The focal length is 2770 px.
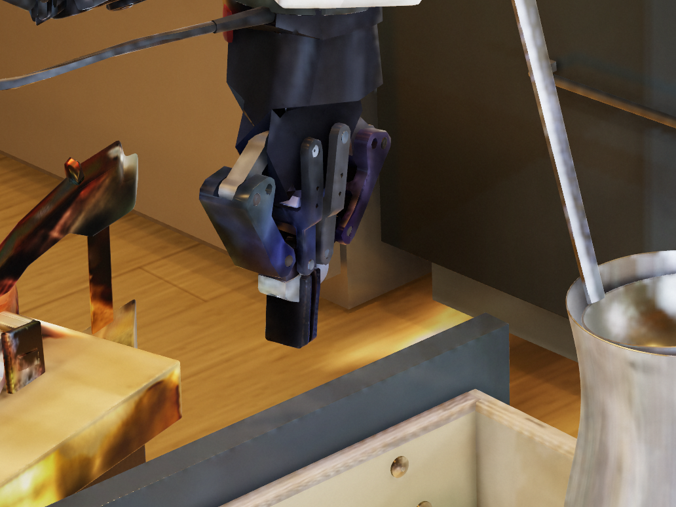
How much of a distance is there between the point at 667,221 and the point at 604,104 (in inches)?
5.48

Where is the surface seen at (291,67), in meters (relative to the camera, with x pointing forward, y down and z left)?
(1.227, -0.082, 0.020)

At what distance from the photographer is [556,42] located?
2927 millimetres

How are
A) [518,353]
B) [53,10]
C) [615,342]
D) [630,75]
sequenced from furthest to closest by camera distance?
[518,353], [630,75], [53,10], [615,342]

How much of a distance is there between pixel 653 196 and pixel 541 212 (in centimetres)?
17.4

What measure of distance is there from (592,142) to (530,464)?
1.633 meters

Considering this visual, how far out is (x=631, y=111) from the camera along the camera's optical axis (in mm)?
2823

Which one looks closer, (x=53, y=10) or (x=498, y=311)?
(x=53, y=10)

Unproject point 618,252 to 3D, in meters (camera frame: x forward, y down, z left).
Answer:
(2.961, -0.001, -0.300)

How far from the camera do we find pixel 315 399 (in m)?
1.299

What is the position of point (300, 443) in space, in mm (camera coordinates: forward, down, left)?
(1290, 88, 18)

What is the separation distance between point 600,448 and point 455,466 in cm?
41.3

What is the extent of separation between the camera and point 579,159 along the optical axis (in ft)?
9.708

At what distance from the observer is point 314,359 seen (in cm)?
322.0

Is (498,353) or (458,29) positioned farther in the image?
(458,29)

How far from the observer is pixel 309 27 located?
1220mm

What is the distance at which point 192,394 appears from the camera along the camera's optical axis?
10.346 feet

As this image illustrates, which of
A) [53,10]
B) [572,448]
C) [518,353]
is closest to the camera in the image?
[53,10]

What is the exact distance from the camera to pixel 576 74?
2920 millimetres

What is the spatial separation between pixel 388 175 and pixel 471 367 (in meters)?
1.856

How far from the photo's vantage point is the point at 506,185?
3059 mm

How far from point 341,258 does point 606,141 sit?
485mm

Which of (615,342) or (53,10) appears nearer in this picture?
(615,342)
